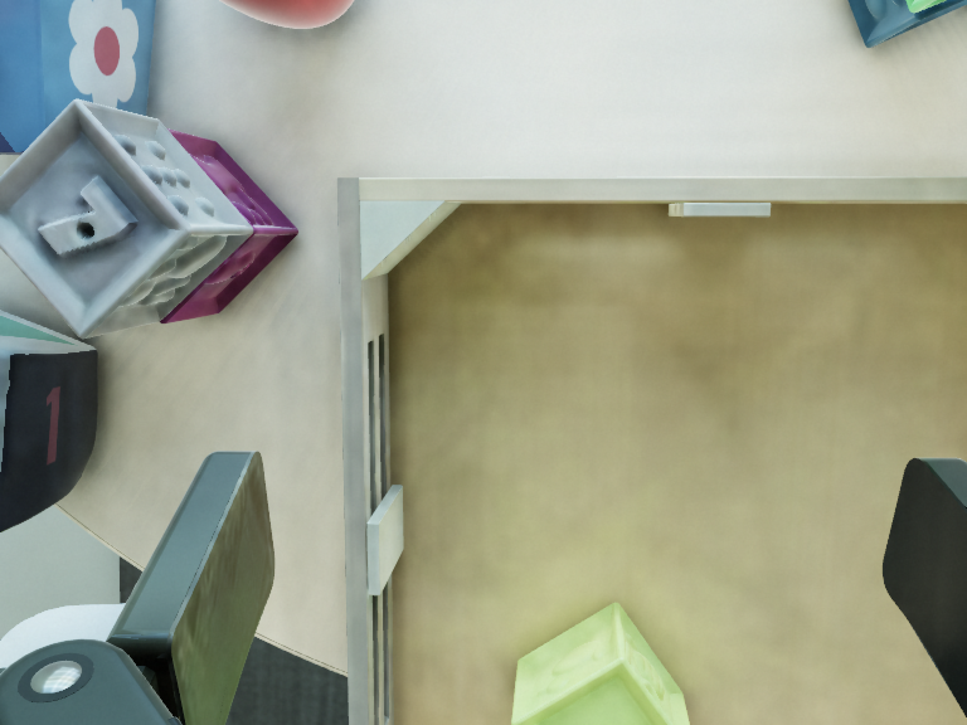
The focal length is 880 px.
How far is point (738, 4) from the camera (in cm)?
35.2
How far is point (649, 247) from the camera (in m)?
0.366
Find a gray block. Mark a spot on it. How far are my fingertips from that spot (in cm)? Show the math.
Where the fingertips would meet: at (570, 461), depth ≈ 13.3 cm
Gray block: at (139, 196), depth ≈ 27.9 cm
Forward = object depth - fingertip depth = 27.9 - 13.3 = 14.6 cm
Right of the fingertips ≈ -12.2 cm
Down from the fingertips ≈ -6.7 cm
Straight-line distance = √(forward² + right² + down²) = √(14.6² + (-12.2)² + (-6.7)²) = 20.2 cm
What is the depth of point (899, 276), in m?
0.358
